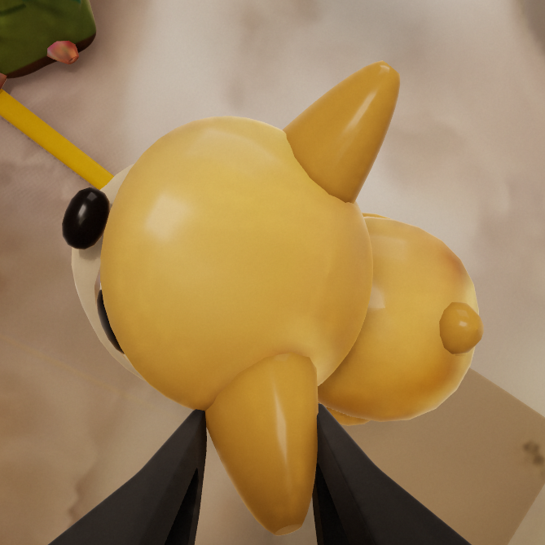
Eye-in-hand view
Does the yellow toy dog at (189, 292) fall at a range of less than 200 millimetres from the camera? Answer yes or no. Yes.
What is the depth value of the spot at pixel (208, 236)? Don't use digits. Ninety-three millimetres.
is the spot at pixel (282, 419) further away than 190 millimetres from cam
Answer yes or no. No.
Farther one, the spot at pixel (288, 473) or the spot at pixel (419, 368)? The spot at pixel (419, 368).
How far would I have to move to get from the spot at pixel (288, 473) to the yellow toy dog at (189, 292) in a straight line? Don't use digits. Forty-six millimetres.
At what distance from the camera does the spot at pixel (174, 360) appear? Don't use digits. Ninety-four millimetres.
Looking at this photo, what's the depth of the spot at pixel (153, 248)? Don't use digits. Ninety millimetres.
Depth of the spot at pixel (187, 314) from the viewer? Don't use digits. Ninety-two millimetres.
